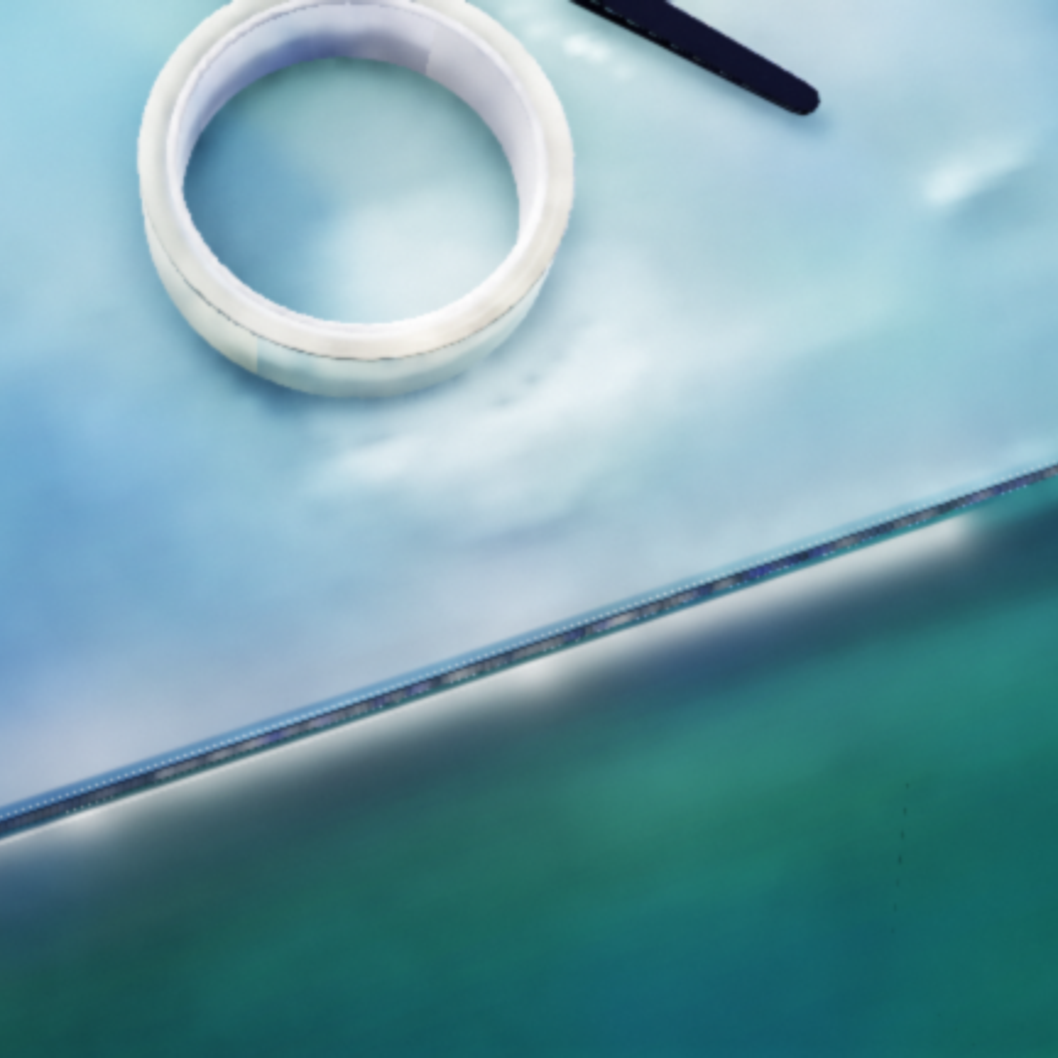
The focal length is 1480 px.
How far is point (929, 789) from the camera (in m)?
0.287
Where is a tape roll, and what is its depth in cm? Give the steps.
Location: (228, 42)
Edge pixels: (142, 199), (573, 199)
Apparent span = 573 - 142 = 431 px
Physical span ≈ 8.4 cm
Distance from the camera = focal length · physical span / apparent span = 1480 · 8.4 / 431 = 28.8 cm
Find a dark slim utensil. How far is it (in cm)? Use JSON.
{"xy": [694, 33], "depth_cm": 32.4}
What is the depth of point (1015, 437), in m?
0.307
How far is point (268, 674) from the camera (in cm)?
28.3
